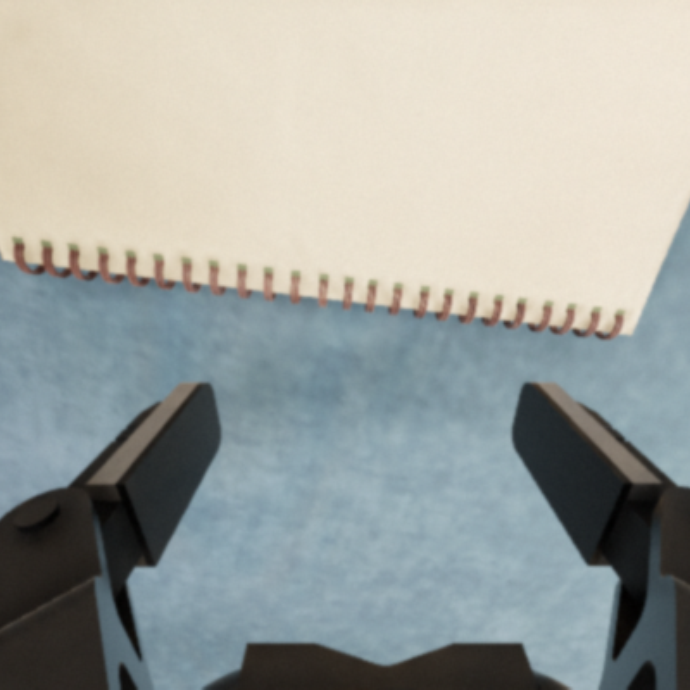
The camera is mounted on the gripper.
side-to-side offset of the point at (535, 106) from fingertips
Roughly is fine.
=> 4 centimetres to the right
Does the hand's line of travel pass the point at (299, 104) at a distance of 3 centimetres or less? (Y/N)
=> N
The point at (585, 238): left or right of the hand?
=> Right
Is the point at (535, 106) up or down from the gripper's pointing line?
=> Up
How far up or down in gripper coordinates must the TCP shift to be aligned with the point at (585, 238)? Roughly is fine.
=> 4 centimetres up
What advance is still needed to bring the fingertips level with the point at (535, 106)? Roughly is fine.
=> About 2 centimetres
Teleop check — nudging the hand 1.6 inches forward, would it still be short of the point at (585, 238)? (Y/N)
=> N
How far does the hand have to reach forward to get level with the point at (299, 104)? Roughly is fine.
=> About 2 centimetres
